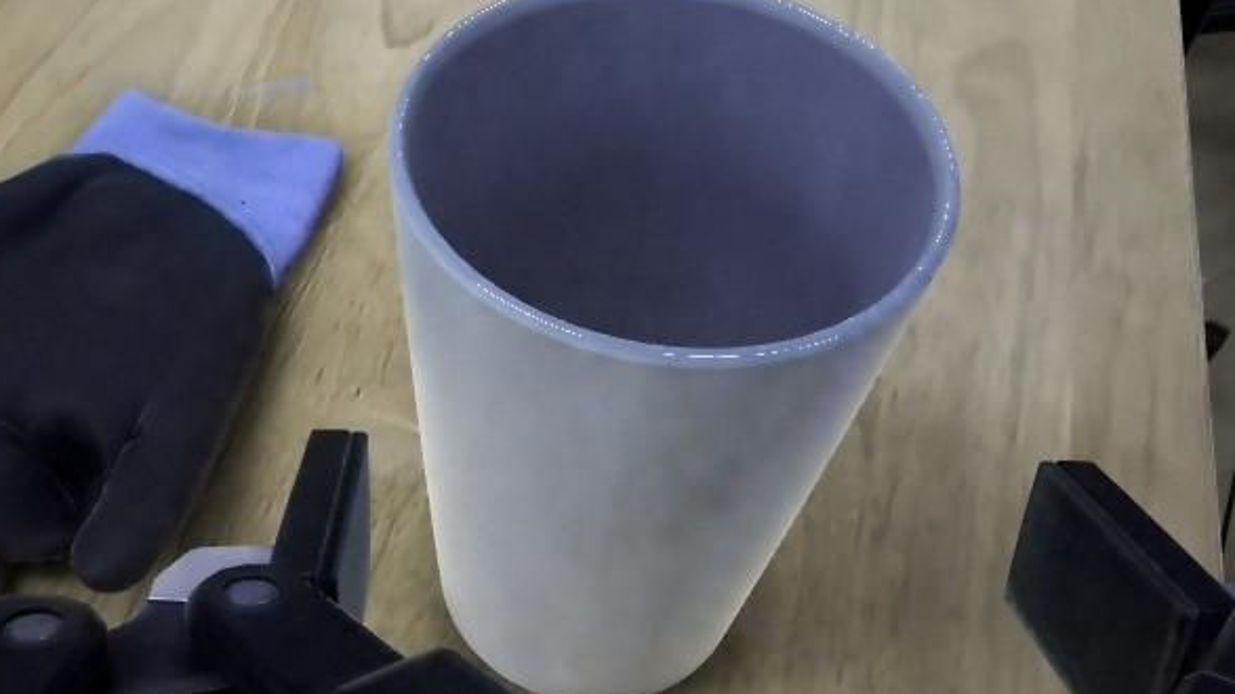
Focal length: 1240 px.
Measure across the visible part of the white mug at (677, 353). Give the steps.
Real size ~ 7.8 cm
Edge pixels: (391, 190), (839, 445)
Size in the image = sqrt((839 - 391)**2 + (445 - 190)**2) = 515 px
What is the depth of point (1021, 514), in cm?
30.4
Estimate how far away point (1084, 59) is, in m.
0.41
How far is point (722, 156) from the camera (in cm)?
22.9
